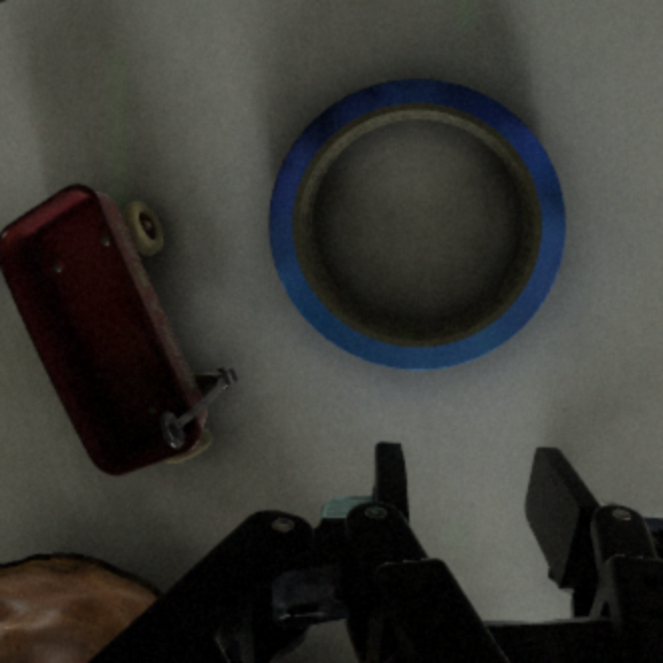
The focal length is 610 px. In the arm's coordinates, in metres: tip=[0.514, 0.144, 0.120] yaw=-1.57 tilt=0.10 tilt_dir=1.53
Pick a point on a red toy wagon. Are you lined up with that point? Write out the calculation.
Red toy wagon: pixel (53, 256)
Where the gripper would land: (455, 395)
Offset right in the image ≈ -0.152 m
Offset up in the image ≈ 0.047 m
Image right, in the arm's axes = (cos(yaw), sin(yaw)) = (cos(-1.57), sin(-1.57)) = (0.001, -1.000)
Image up, in the arm's axes = (-sin(yaw), cos(yaw)) = (1.000, 0.001)
Move = offset right * image right + offset up * image up = -0.152 * (0.001, -1.000) + 0.047 * (1.000, 0.001) = (0.047, 0.152) m
Target = tip + move = (0.514, 0.144) + (0.047, 0.152) = (0.561, 0.296) m
Distance to move = sqrt(0.047^2 + 0.152^2) = 0.159 m
Lined up (within 0.02 m)? 0.159 >= 0.02, so no
